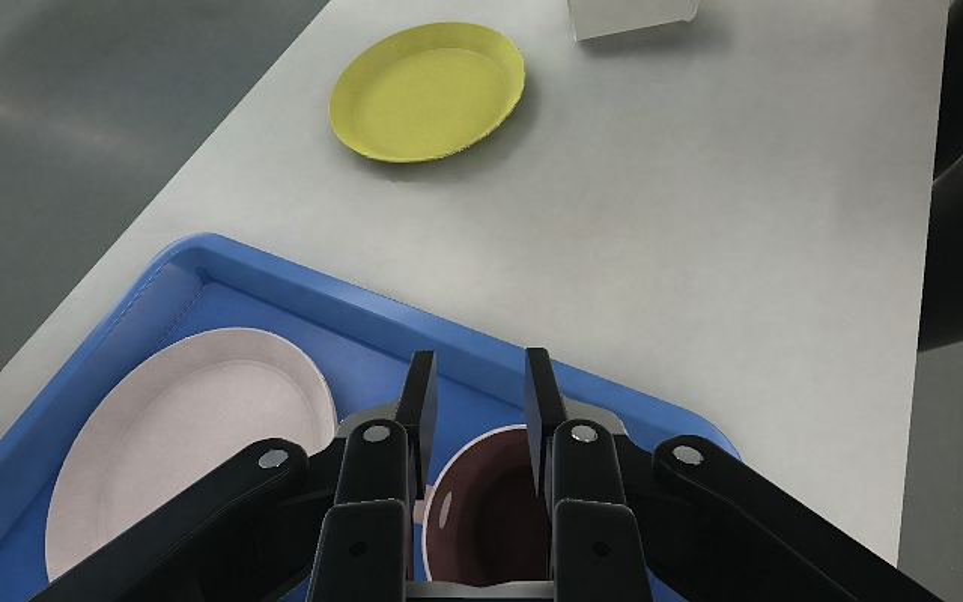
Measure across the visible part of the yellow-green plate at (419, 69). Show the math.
Actual size ≈ 18.3 cm
Opposite edges: (331, 124), (523, 60)
Size in the image = √((523 − 331)² + (124 − 60)²) = 202 px
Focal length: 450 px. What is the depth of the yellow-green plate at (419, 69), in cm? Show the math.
Distance = focal length × actual size / size in the image = 450 × 18.3 / 202 = 40.8 cm
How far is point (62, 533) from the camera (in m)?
0.274
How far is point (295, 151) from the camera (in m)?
0.431
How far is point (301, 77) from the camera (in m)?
0.483
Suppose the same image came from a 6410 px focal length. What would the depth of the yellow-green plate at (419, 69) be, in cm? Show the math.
Distance = focal length × actual size / size in the image = 6410 × 18.3 / 202 = 580.7 cm
